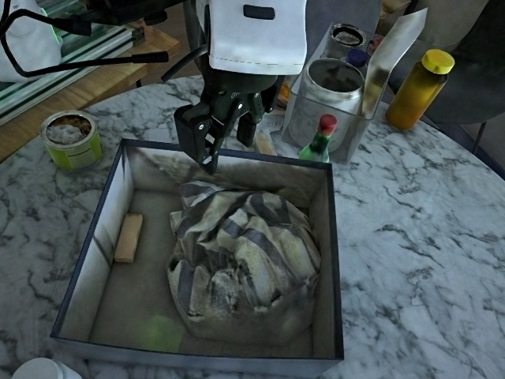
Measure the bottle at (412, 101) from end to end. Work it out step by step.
Real size ≈ 13.5 cm
Edges: (396, 127), (431, 71)
Size in the image = √((431 - 396)² + (127 - 71)²) = 66 px
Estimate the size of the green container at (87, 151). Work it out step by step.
Real size ≈ 10.4 cm
Edges: (59, 112), (87, 168)
Size in the image = √((87 - 59)² + (168 - 112)²) = 63 px
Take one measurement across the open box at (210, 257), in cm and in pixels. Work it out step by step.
Real size ≈ 31.9 cm
Edges: (82, 246), (339, 270)
Size in the image = √((339 - 82)² + (270 - 246)²) = 258 px
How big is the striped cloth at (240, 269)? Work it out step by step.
Real size ≈ 22.4 cm
Edges: (230, 341), (252, 189)
Size in the image = √((252 - 230)² + (341 - 189)²) = 154 px
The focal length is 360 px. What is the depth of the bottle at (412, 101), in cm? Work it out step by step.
Depth = focal length · real size / size in the image = 360 · 13.5 / 66 = 73.6 cm
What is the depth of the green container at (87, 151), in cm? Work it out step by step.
Depth = focal length · real size / size in the image = 360 · 10.4 / 63 = 59.4 cm
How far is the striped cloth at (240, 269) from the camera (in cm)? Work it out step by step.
Depth = focal length · real size / size in the image = 360 · 22.4 / 154 = 52.4 cm
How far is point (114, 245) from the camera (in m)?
0.540
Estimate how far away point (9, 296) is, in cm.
49.5
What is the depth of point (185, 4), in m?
1.021
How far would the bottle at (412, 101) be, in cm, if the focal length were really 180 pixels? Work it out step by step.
Depth = focal length · real size / size in the image = 180 · 13.5 / 66 = 36.8 cm
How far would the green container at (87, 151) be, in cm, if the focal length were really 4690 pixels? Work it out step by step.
Depth = focal length · real size / size in the image = 4690 · 10.4 / 63 = 774.2 cm
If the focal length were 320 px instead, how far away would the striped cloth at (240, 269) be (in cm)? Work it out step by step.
Depth = focal length · real size / size in the image = 320 · 22.4 / 154 = 46.5 cm
